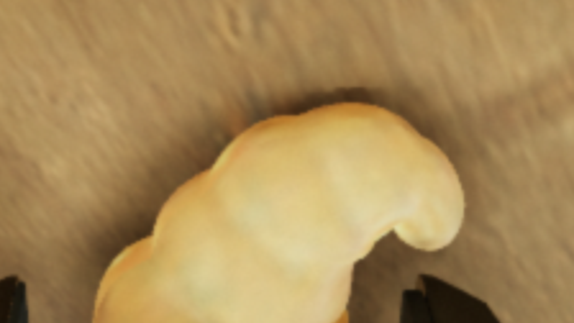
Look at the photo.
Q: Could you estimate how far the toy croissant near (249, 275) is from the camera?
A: 13.4 centimetres.
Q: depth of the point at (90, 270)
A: 16.0 centimetres.
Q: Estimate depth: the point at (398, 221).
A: 13.9 centimetres.
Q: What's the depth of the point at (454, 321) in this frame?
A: 14.4 centimetres.
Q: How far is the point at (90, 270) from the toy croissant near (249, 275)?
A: 3.5 centimetres.
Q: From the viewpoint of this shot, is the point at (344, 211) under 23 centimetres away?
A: Yes.
